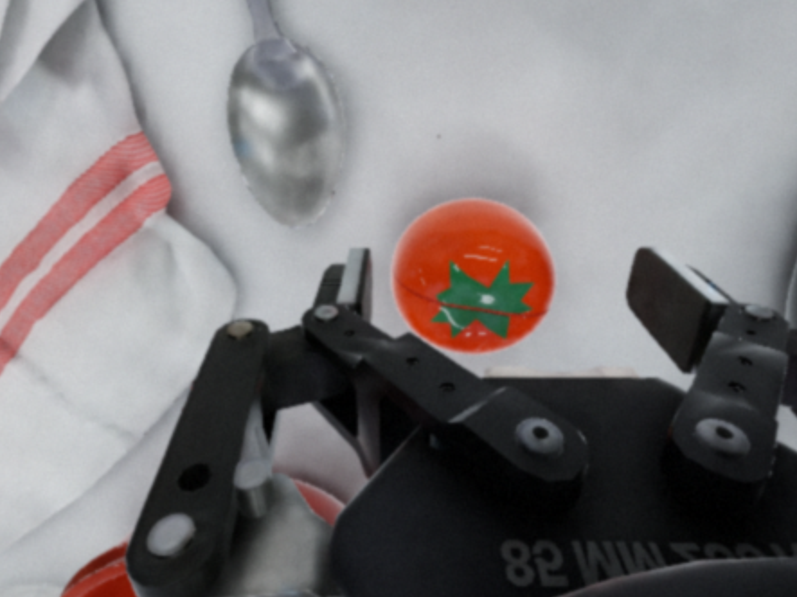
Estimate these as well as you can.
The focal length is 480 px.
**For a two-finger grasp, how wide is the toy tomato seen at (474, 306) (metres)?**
roughly 0.057 m

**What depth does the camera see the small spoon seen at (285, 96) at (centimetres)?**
Depth: 17.5 cm.

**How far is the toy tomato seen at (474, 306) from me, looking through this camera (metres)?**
Looks like 0.164 m.

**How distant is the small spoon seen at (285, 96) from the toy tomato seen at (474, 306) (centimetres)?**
10.1 cm

